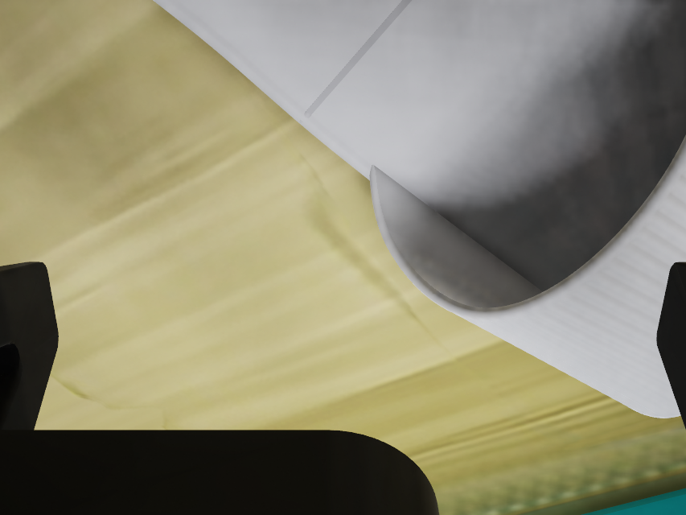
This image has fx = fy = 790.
**Question:** How much distance lies between the surface at [142, 507] and the surface at [560, 257], point to point (inches)?
**Answer:** 7.5 inches

**Question:** From the surface at [519, 38], how far is the surface at [7, 322] (inches)?
**Answer:** 4.9 inches

**Question:** I'd like the distance from the camera to the surface at [142, 507]. Measure in inches.
**Answer:** 1.4 inches

